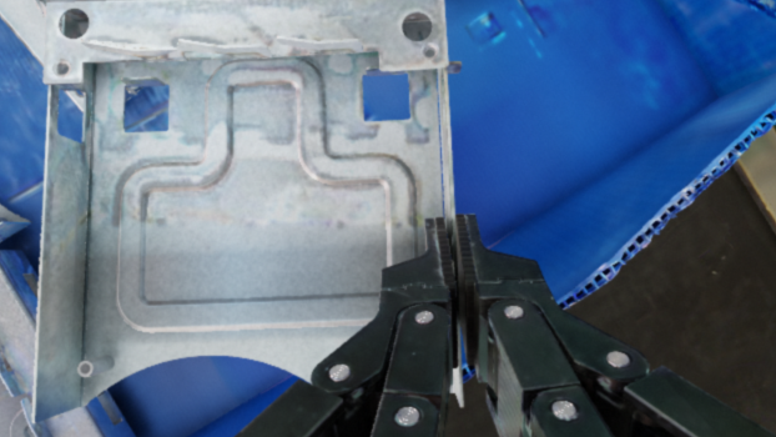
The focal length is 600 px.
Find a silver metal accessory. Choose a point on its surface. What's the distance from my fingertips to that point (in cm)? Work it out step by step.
Where the fingertips would meet: pixel (449, 244), depth ≈ 16.7 cm
Silver metal accessory: pixel (167, 242), depth ≈ 17.8 cm
Forward = object depth - fingertip depth = 17.8 - 16.7 = 1.1 cm
Right of the fingertips ≈ -8.3 cm
Down from the fingertips ≈ 0.0 cm
Straight-line distance = √(forward² + right² + down²) = √(1.1² + (-8.3)² + 0.0²) = 8.4 cm
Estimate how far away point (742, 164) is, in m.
0.49
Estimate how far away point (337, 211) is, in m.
0.18
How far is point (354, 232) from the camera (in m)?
0.18
